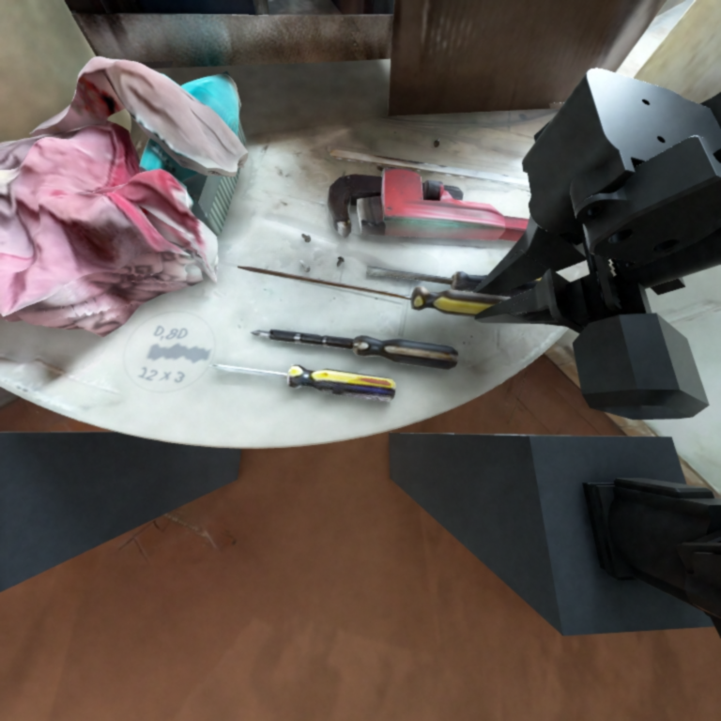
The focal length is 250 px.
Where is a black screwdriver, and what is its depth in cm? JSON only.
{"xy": [438, 360], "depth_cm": 20.9}
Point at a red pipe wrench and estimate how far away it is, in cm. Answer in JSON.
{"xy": [397, 206], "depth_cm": 24.5}
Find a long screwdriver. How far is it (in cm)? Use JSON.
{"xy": [461, 306], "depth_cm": 20.6}
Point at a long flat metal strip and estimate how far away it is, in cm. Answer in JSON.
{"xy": [465, 172], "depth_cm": 29.7}
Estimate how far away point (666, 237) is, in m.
0.085
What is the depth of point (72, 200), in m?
0.161
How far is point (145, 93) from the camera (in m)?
0.161
